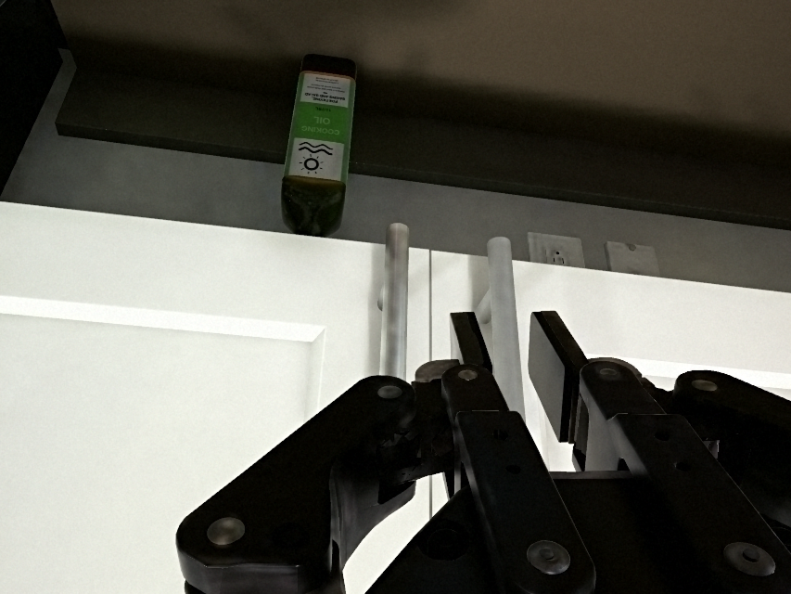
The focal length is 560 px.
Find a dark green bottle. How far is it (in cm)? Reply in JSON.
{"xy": [313, 187], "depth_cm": 61.7}
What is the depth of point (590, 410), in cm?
12.0
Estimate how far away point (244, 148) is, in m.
0.74
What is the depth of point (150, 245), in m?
0.29
